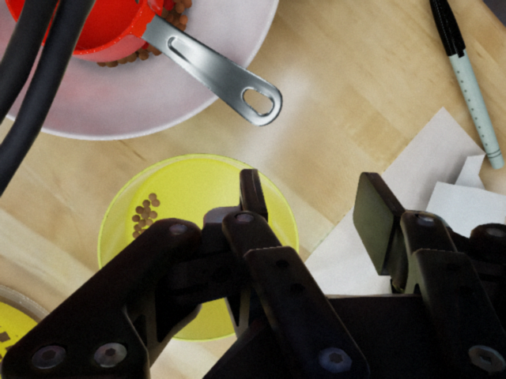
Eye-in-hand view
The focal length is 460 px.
* **fingertips to the red container located at (115, 29):** 91 mm to the left / 50 mm up / 108 mm forward
* **viewer distance to the marker located at (483, 123):** 314 mm
* **finger alignment to the small brown balls located at (144, 215):** 88 mm to the left / 67 mm down
* **in-plane offset from the gripper axis to the spot at (200, 351):** 55 mm to the left / 175 mm down
* **fingertip centering move for the spot at (81, 91):** 108 mm to the left / 21 mm up
* **the marker located at (483, 123) side relative to gripper (left/right):** right
* **L/R of the spot at (327, 131) w.r.t. gripper:** right
